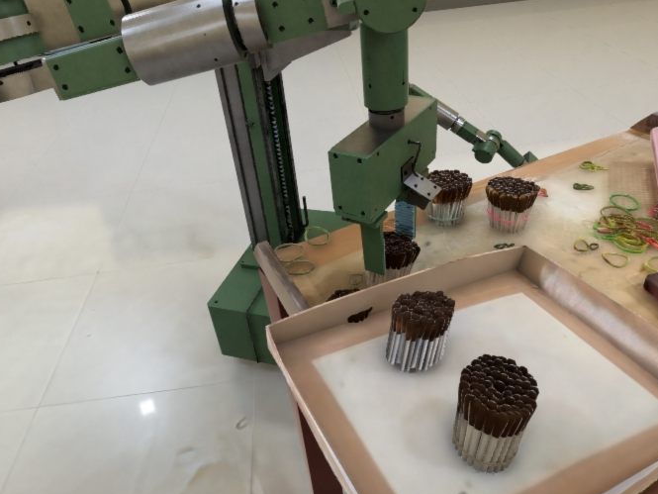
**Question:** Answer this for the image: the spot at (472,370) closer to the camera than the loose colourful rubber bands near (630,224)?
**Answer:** yes

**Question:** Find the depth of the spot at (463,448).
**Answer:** The camera sees the spot at (463,448) at a depth of 39.9 centimetres.

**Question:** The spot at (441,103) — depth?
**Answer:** The spot at (441,103) appears at a camera distance of 152.2 centimetres.

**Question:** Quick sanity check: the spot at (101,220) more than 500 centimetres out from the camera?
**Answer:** no

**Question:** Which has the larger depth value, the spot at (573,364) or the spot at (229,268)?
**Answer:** Between the spot at (229,268) and the spot at (573,364), the one that lies farther from the camera is the spot at (229,268).

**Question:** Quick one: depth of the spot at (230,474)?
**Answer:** Seen from the camera, the spot at (230,474) lies at a depth of 126.0 centimetres.

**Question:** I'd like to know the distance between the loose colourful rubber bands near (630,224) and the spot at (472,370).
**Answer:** distance from the loose colourful rubber bands near (630,224) to the spot at (472,370) is roughly 40.7 centimetres

